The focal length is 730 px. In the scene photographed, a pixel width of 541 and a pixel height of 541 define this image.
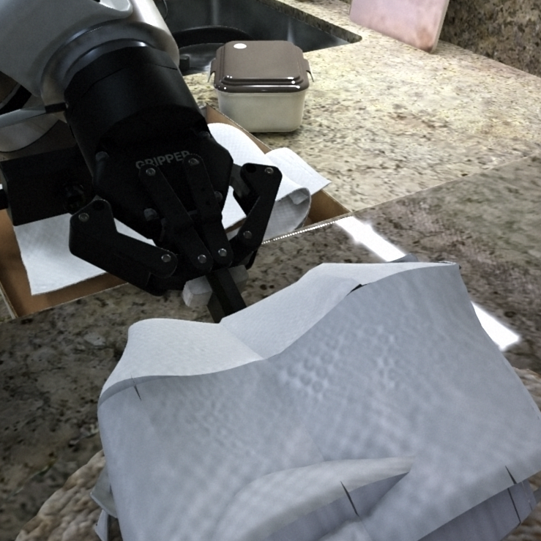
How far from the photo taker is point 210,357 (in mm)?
292

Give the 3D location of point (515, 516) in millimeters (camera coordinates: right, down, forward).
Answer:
(79, 79, 235)

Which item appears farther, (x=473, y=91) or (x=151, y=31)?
(x=473, y=91)

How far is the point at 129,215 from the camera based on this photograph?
15.50 inches

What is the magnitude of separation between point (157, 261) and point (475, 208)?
0.299 meters

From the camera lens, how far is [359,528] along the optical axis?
0.724 ft

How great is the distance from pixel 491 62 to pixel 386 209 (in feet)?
2.487

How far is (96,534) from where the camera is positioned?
32.3 cm

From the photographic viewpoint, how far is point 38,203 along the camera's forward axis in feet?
1.579

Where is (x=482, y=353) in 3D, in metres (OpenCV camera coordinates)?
(0.076, 0.030, 0.263)

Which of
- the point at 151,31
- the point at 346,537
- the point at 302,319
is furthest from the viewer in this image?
the point at 151,31

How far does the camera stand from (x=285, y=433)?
25.6 centimetres

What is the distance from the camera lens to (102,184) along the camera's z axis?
15.48 inches

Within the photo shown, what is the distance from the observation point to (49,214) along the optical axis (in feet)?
1.614

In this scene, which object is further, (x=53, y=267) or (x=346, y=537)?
(x=53, y=267)

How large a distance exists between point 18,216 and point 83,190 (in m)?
0.045

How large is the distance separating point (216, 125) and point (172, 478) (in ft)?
2.172
